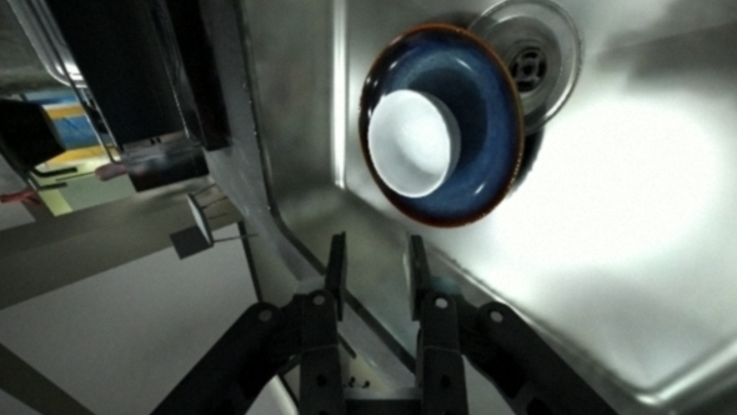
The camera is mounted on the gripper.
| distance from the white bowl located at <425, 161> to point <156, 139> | 17.5 inches |
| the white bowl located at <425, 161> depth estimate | 14.0 inches |
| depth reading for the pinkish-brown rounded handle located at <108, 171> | 15.7 inches |
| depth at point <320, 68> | 16.4 inches |
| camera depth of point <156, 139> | 18.5 inches |
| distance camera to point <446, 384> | 3.0 inches |
